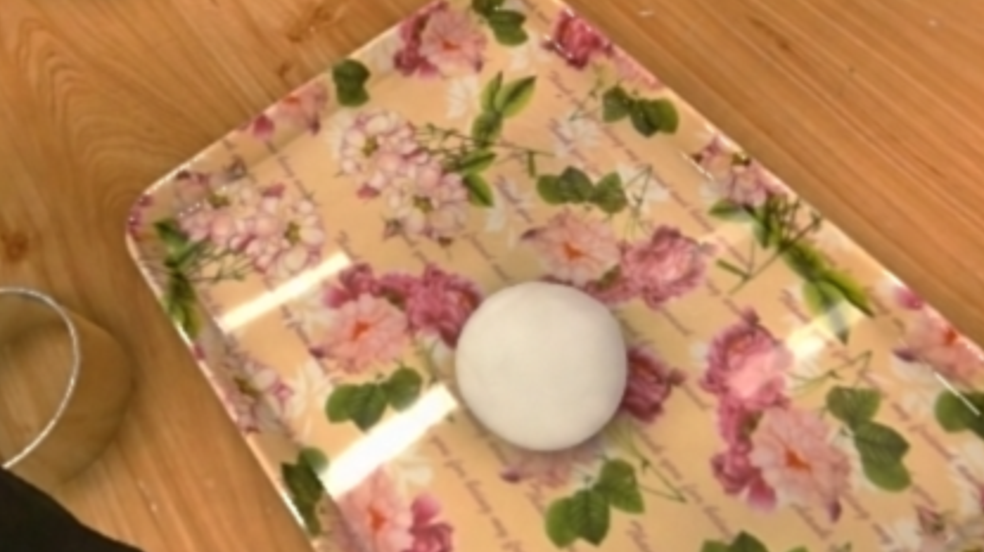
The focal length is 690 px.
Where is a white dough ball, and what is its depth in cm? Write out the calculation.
Position in the image: (556, 370)
Endpoints: (455, 366), (625, 366)
Size in pixels = 625 - 455 = 170 px
True size: about 5.7 cm
Distance from the camera = focal length * true size / size in pixels = 690 * 5.7 / 170 = 23.1 cm
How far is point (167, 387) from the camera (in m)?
0.270
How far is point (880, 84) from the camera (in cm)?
30.0
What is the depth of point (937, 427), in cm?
23.7
